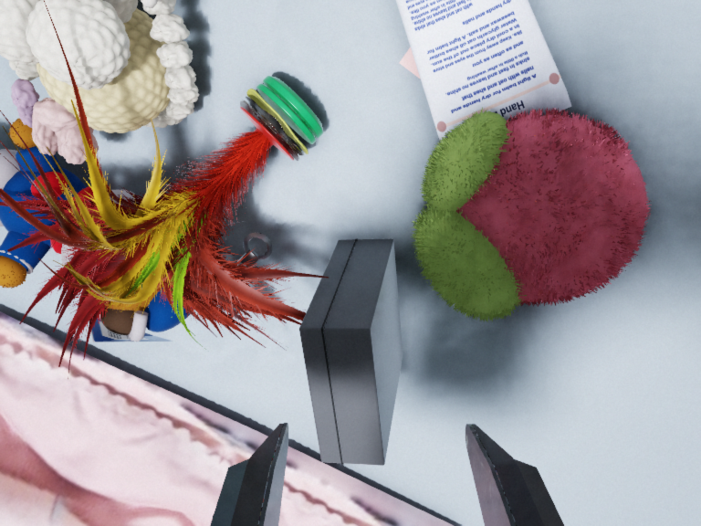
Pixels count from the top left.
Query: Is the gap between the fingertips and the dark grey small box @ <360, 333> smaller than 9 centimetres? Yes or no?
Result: yes
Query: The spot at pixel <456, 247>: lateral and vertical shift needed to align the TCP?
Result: Correction is 3.6 centimetres right and 4.1 centimetres up.
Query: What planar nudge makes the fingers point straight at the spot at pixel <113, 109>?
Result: 10.2 centimetres left and 9.8 centimetres up, then it's aligned.
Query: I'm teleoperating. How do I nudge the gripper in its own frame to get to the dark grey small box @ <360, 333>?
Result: In the gripper's own frame, the offset from the fingertips to the dark grey small box @ <360, 333> is 0.5 centimetres left, 1.7 centimetres up and 3.9 centimetres forward.
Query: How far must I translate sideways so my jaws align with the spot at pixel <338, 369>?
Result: For the spot at pixel <338, 369>: 1.3 centimetres left.
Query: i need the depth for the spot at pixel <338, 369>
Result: Around 24.5 centimetres.
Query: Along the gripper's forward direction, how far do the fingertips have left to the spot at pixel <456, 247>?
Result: Approx. 7.2 centimetres.
